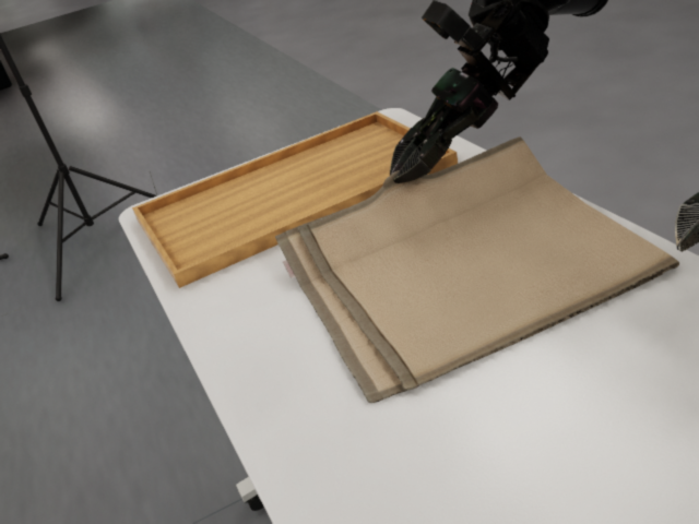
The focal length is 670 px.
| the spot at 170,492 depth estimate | 5.5 ft |
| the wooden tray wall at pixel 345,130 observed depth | 4.2 ft |
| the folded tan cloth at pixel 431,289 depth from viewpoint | 2.8 ft |
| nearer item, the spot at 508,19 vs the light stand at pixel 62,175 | the spot at 508,19 |
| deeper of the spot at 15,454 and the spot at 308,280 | the spot at 15,454 |
